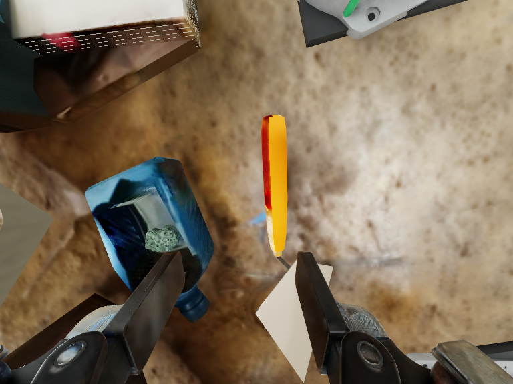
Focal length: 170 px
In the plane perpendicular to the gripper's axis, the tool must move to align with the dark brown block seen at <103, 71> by 17.4 cm left and 14.1 cm up.
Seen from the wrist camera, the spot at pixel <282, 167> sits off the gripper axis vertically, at 3.3 cm up.
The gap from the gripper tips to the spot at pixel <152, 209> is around 18.5 cm.
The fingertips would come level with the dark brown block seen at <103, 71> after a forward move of 15.8 cm.
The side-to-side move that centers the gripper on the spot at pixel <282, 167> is 3.7 cm right.
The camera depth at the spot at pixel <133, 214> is 22.6 cm.
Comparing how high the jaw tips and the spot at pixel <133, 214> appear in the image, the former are lower.
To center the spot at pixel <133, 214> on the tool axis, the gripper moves 15.7 cm left and 3.4 cm down.
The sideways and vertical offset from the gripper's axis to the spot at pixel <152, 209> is 13.0 cm left and 2.7 cm down.
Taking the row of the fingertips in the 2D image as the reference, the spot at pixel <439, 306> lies below it.
